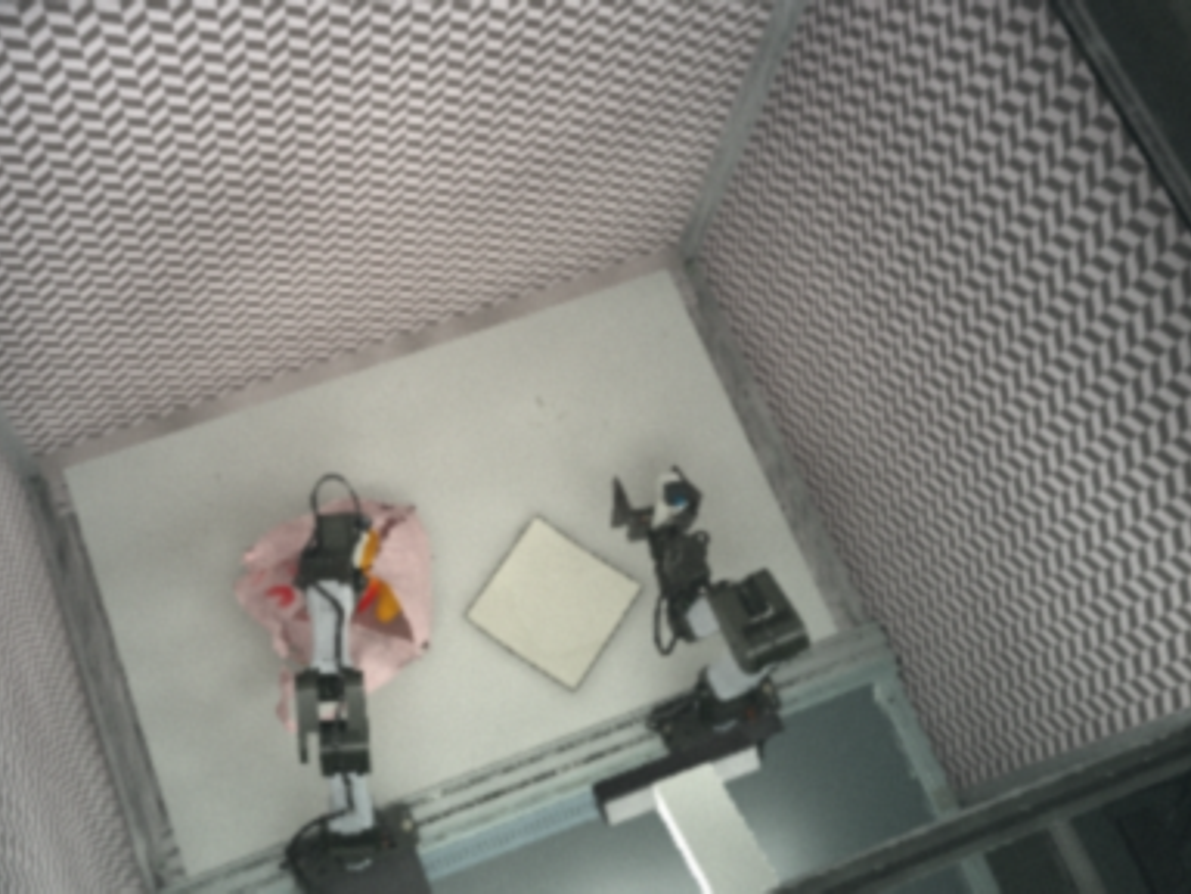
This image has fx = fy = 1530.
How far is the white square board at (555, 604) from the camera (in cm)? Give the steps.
Real size ~ 20.7 cm
Opposite edges: (499, 567), (607, 639)
Size in the image = sqrt((607 - 499)**2 + (639 - 567)**2) = 130 px
Depth = focal length * real size / size in the image = 1530 * 20.7 / 130 = 243.6 cm
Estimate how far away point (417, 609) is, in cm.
233.2
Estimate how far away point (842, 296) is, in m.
2.218
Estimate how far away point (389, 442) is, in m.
2.567
